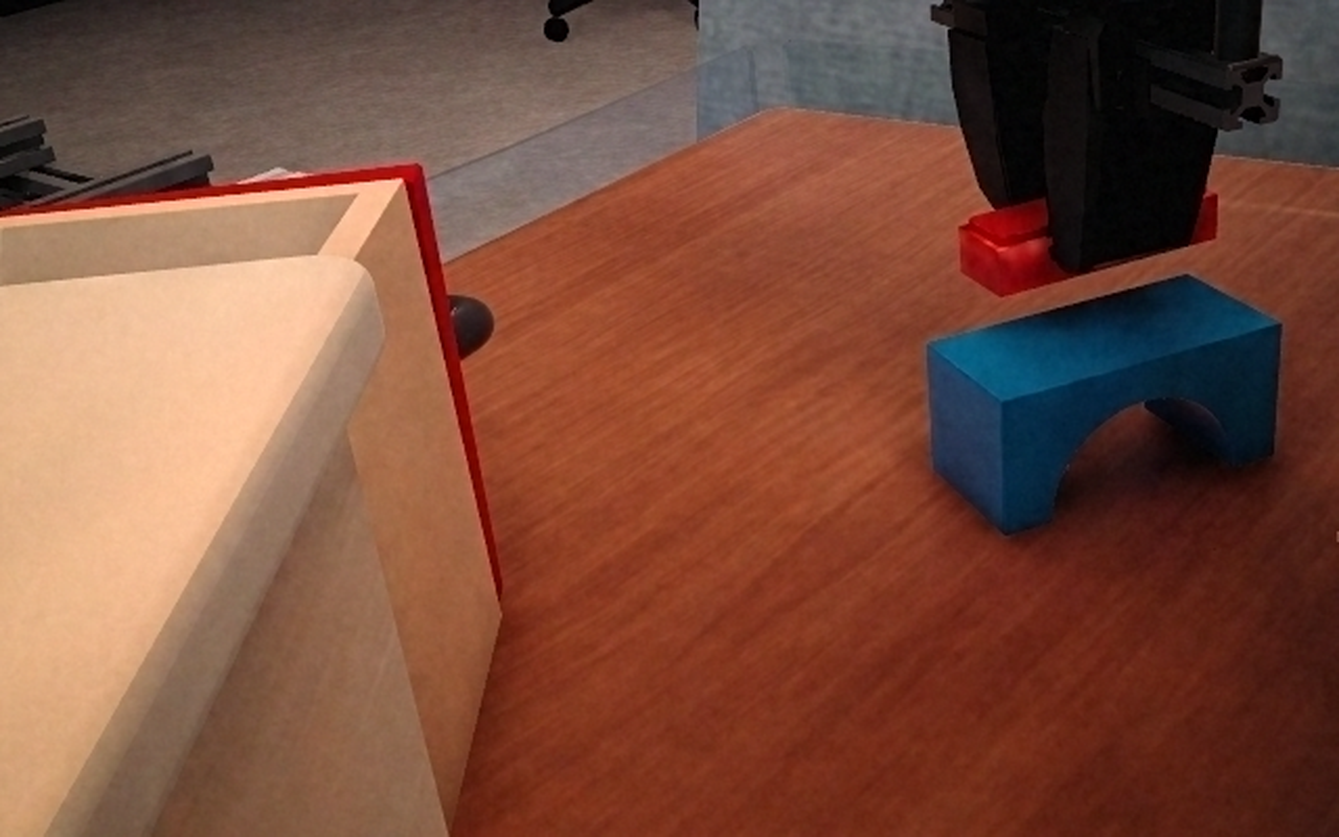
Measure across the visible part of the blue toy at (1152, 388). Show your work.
Real size ≈ 6.7 cm
Endpoints: (931, 448), (1280, 355)
Size in the image = √((1280 − 931)² + (448 − 355)²) = 361 px
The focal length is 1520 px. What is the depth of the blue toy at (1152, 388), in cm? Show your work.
Depth = focal length × real size ÷ size in the image = 1520 × 6.7 ÷ 361 = 28.2 cm
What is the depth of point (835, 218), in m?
0.442
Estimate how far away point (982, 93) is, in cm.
28.9
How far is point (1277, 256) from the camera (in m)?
0.380
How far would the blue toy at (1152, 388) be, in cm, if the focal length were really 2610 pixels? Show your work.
Depth = focal length × real size ÷ size in the image = 2610 × 6.7 ÷ 361 = 48.4 cm
